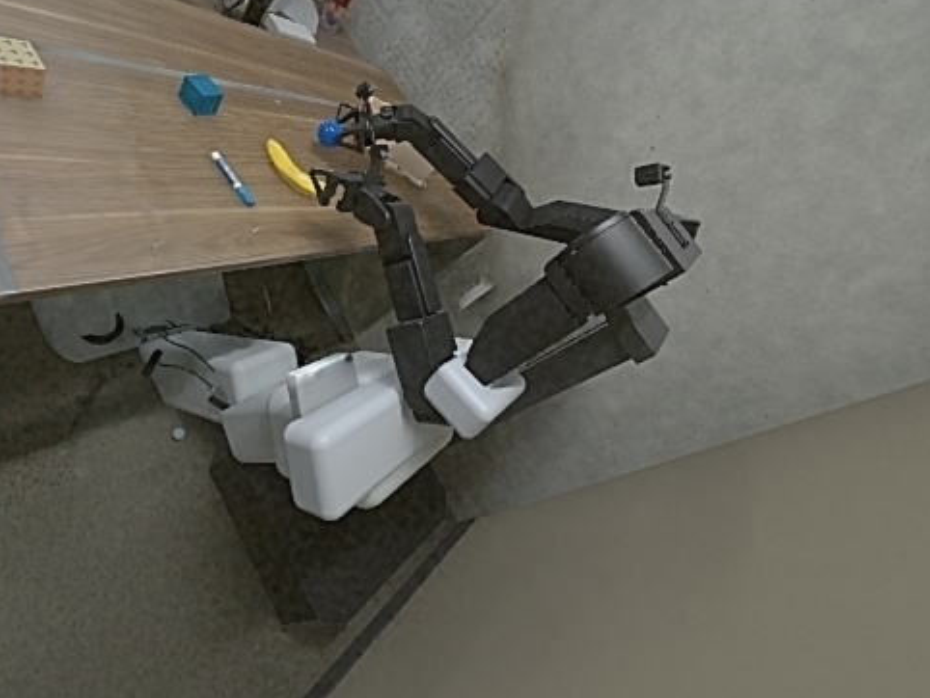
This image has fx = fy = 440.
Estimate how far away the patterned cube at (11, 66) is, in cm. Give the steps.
Actual size ~ 8.1 cm
Edge pixels: (7, 96), (15, 40)
Apparent size = sqrt((15 - 7)**2 + (96 - 40)**2) = 57 px
Depth = focal length * actual size / apparent size = 440 * 8.1 / 57 = 62.5 cm
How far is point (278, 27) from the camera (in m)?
1.331
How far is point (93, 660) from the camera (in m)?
1.022
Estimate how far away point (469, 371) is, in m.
0.735
